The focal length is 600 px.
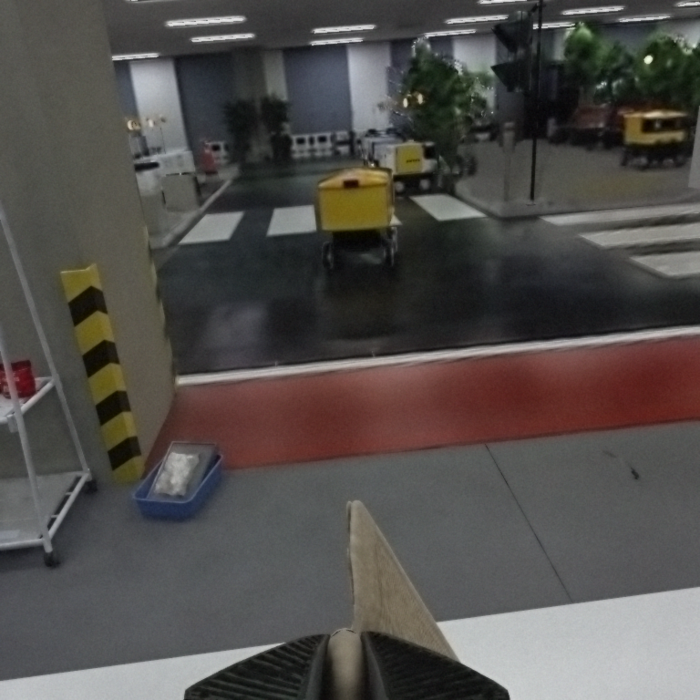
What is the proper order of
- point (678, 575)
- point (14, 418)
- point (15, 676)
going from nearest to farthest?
point (15, 676), point (678, 575), point (14, 418)

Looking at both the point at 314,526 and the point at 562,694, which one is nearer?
the point at 562,694

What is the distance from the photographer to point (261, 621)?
1547 mm

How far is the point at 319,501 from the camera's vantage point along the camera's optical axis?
2002 millimetres

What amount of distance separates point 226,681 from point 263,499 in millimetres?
1960

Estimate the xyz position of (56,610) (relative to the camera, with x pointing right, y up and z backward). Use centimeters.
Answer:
(-79.9, -70.9, -163.8)

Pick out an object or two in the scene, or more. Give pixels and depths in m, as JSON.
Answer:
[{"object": "rack", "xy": [38, 497], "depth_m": 1.748}, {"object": "crumpled white packet", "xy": [180, 481], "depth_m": 2.054}, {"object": "blue bin", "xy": [189, 509], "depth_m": 1.948}]

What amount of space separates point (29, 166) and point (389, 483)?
1.51m

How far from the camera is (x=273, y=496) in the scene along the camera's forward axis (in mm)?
2051

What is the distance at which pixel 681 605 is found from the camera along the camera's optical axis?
0.52 m

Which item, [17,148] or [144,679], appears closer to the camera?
[144,679]

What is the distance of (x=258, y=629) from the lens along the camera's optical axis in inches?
59.94

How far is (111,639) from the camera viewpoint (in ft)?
5.02

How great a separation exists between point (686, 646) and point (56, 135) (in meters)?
1.95

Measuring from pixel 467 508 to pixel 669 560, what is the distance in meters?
0.57

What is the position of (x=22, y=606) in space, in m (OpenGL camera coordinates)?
(-0.905, -0.709, -1.661)

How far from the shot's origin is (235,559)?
5.815ft

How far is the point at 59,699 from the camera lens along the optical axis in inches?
18.81
